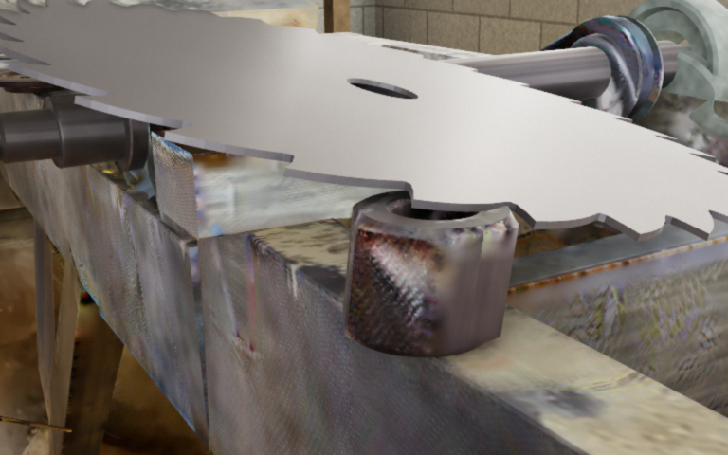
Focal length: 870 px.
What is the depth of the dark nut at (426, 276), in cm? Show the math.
Physical size ≈ 4.1 cm
Endpoints: (346, 265), (507, 289)
Size in the image = √((507 - 346)² + (289 - 265)²) = 163 px
Distance = focal length × physical size / size in the image = 870 × 4.1 / 163 = 21.9 cm
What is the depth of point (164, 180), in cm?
33.5
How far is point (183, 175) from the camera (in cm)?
31.3
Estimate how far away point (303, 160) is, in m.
0.221
